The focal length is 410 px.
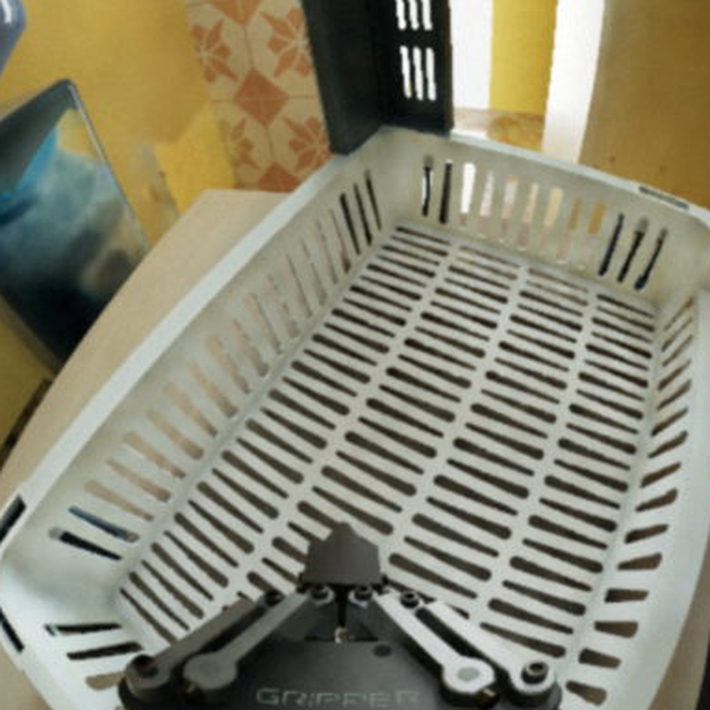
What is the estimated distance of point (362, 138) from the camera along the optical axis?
0.268m

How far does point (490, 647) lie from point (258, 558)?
16.2 cm

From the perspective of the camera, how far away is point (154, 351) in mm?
186

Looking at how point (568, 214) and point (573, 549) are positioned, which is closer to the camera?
point (573, 549)

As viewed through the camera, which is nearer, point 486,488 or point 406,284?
point 486,488

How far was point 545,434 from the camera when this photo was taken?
0.226 meters

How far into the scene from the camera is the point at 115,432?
174mm

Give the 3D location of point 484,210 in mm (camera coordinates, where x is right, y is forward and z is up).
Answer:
(517, 1490, 558)

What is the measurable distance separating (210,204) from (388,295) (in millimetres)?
248

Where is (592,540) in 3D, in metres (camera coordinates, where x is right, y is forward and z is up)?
(0.134, 0.193, -0.111)

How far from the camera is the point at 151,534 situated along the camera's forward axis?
0.693ft

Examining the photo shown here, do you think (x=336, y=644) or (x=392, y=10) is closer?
(x=336, y=644)

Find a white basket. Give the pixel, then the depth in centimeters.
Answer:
(36, 583), 14.3 centimeters

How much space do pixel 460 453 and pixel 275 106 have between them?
1.064m

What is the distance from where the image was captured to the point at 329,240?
0.267 metres

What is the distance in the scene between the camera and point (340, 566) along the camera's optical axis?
124 millimetres

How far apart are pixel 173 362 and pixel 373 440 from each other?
0.392ft

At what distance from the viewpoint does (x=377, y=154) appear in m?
0.281
